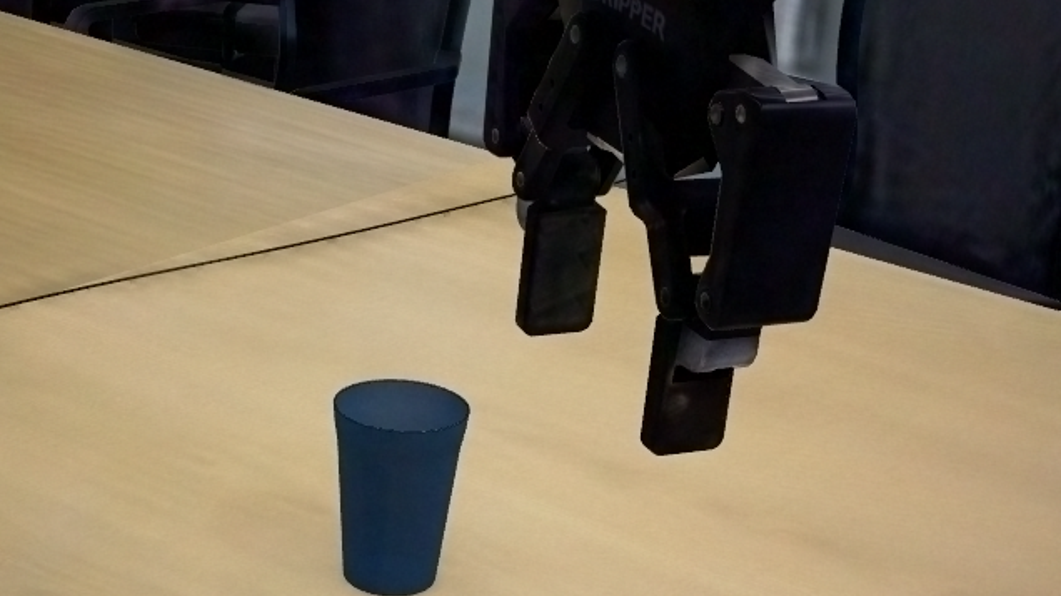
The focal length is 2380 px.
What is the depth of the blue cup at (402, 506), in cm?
151.4
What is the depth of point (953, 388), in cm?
190.7
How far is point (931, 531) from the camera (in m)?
1.645
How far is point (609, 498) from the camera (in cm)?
165.9
